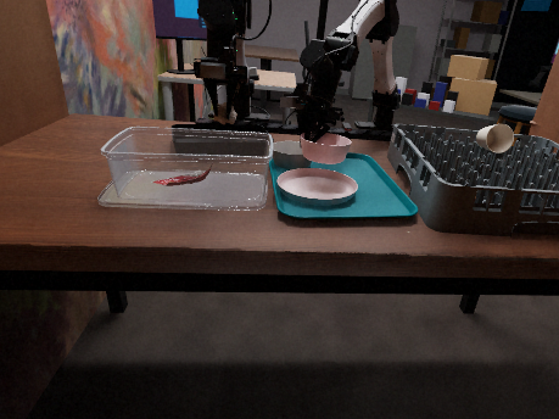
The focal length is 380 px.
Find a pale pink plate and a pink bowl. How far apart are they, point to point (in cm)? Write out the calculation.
Pale pink plate: pixel (333, 193), depth: about 87.5 cm
Pink bowl: pixel (334, 149), depth: about 82.6 cm
Difference in the image plane: about 9.3 cm
Depth difference = 87.5 - 82.6 = 4.9 cm
Distance = sqrt(difference in the image plane^2 + depth difference^2) = sqrt(9.3^2 + 4.9^2) = 10.5 cm
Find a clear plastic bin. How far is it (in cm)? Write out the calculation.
Pixel: (246, 161)
Edge pixels: (107, 163), (268, 165)
Size in the image = sqrt((268 - 107)^2 + (165 - 163)^2) = 161 px
Real size: about 29.5 cm
Distance = focal length * real size / size in the image = 380 * 29.5 / 161 = 69.6 cm
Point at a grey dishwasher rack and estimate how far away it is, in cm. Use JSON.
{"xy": [446, 199], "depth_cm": 74.3}
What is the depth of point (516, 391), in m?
1.35
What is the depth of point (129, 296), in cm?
159.2
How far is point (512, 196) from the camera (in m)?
0.75
